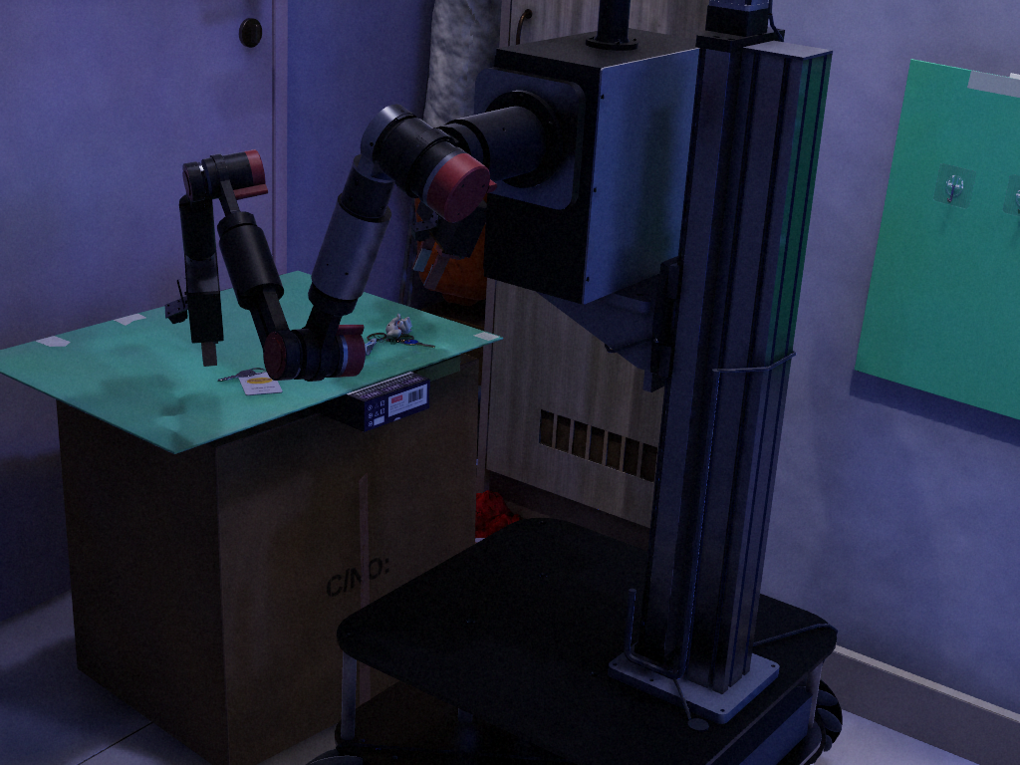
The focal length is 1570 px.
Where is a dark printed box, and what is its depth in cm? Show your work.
Pixel: (373, 404)
Edge pixels: (334, 420), (430, 386)
Apparent span = √((430 - 334)² + (420 - 386)²) = 102 px
Actual span ≈ 15.5 cm
Distance = focal length × actual span / apparent span = 1570 × 15.5 / 102 = 238.6 cm
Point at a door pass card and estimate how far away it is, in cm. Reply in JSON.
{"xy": [261, 381], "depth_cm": 232.5}
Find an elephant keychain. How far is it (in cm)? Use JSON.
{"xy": [402, 328], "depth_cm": 252.7}
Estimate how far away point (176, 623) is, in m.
2.42
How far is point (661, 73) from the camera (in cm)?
197.9
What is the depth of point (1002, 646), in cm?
252.1
